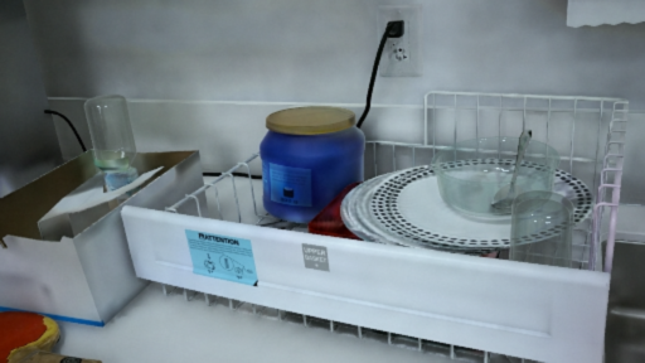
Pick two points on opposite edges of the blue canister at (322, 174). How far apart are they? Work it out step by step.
True size ≈ 16.2 cm
Edge pixels: (262, 178), (363, 172)
Size in pixels = √((363 − 262)² + (178 − 172)²) = 101 px
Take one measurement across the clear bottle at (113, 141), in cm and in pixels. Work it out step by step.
True size ≈ 5.7 cm
Edge pixels: (93, 145), (134, 137)
Size in pixels = √((134 − 93)² + (145 − 137)²) = 42 px
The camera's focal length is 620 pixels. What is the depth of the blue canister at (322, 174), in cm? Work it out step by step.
Distance from the camera = focal length × true size ÷ size in pixels = 620 × 16.2 ÷ 101 = 99.4 cm
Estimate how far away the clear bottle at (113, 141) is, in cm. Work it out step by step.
Distance from the camera = focal length × true size ÷ size in pixels = 620 × 5.7 ÷ 42 = 84.1 cm
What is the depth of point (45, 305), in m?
0.784
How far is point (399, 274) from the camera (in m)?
0.617
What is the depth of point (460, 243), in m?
0.703
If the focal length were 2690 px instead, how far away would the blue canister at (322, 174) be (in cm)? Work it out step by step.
Distance from the camera = focal length × true size ÷ size in pixels = 2690 × 16.2 ÷ 101 = 431.5 cm
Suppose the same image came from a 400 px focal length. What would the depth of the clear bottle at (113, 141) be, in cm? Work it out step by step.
Distance from the camera = focal length × true size ÷ size in pixels = 400 × 5.7 ÷ 42 = 54.3 cm
